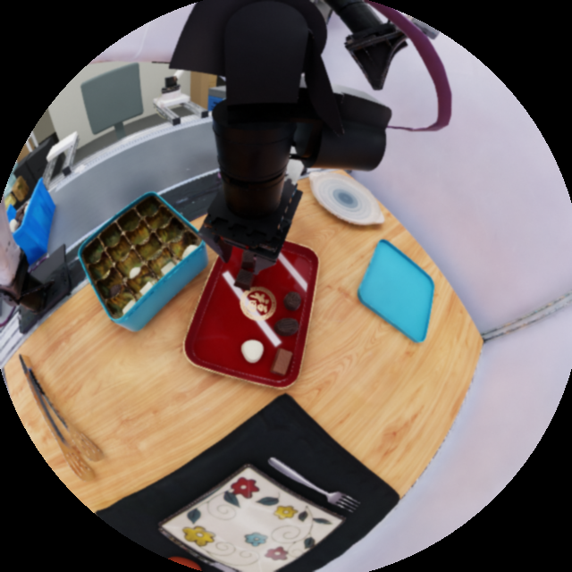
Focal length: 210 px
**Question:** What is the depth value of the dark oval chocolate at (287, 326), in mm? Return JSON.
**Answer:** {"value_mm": 290}

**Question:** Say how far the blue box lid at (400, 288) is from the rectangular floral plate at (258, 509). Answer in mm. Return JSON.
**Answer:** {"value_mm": 486}

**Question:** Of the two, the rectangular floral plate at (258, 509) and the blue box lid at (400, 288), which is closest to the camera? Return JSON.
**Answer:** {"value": "rectangular floral plate"}

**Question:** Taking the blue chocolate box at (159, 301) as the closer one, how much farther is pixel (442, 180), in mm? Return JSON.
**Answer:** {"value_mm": 120}

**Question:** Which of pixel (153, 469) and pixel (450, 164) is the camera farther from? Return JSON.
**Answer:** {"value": "pixel (450, 164)"}

